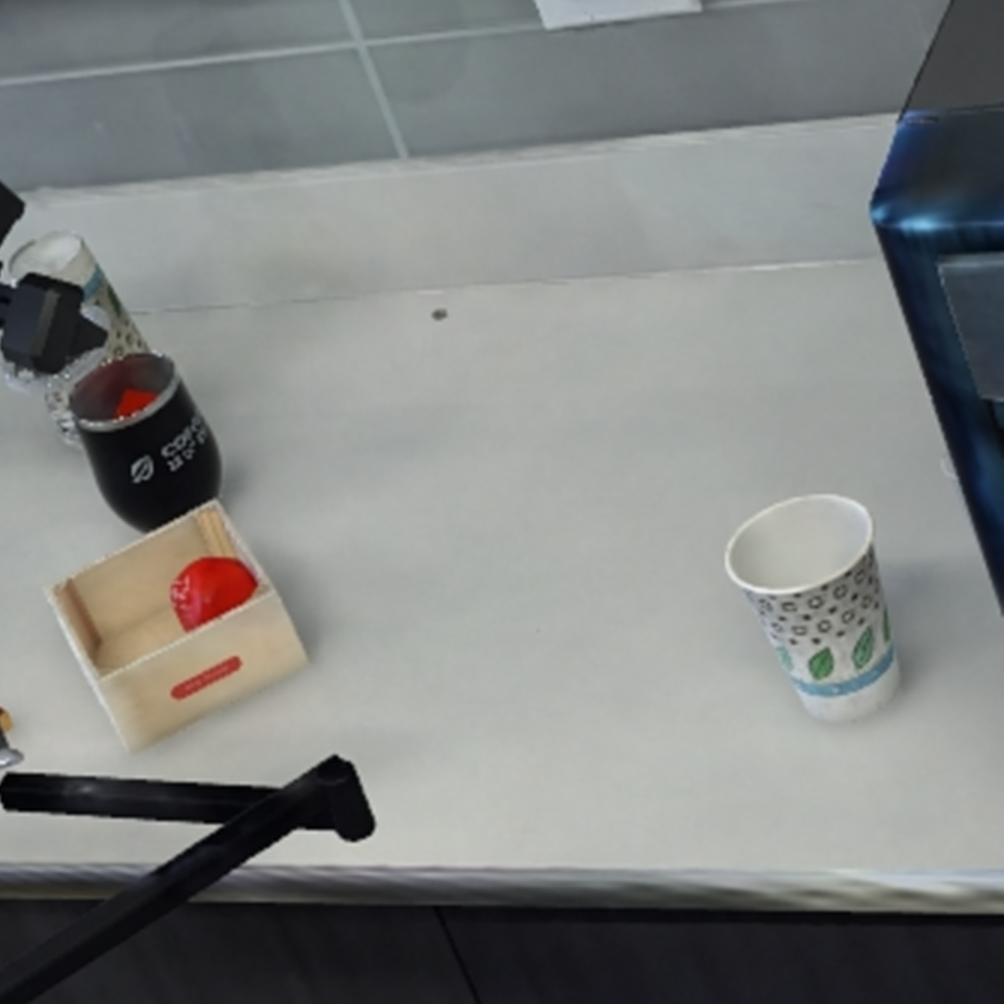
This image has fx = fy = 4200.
The estimated width of the paper cup located at (837,606) is 0.07 m.
Measured from the camera, the wooden box located at (133,609) is 2.85 m away.
From the paper cup located at (837,606) to the wooden box located at (133,609) it is 0.57 m.
The longest visible dimension of the paper cup located at (837,606) is 0.13 m.
